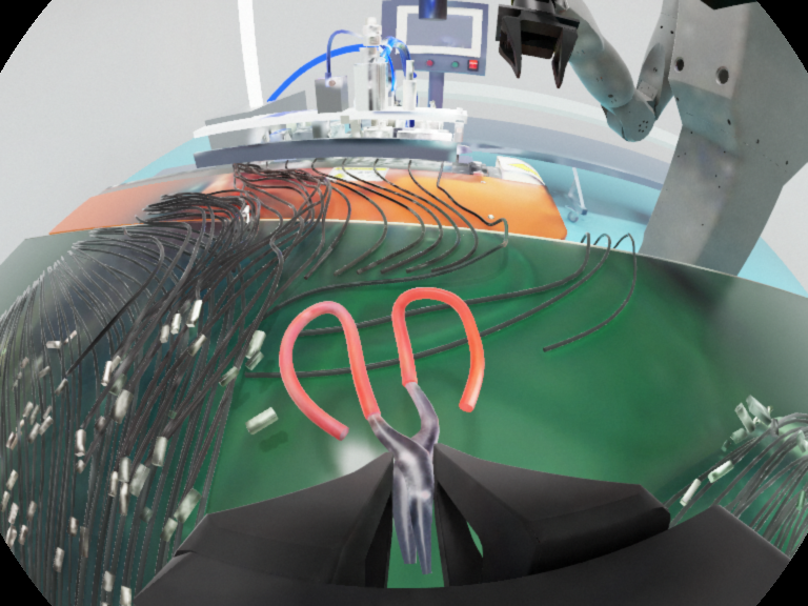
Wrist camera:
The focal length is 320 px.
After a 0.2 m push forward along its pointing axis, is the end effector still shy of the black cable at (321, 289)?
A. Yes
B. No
B

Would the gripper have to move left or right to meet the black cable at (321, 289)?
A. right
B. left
B

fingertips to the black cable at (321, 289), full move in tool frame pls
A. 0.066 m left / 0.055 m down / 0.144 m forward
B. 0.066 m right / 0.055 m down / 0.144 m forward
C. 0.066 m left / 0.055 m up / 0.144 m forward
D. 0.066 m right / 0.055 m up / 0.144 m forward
C

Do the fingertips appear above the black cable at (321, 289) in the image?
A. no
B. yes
A

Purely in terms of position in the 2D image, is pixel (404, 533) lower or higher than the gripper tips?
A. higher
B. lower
B

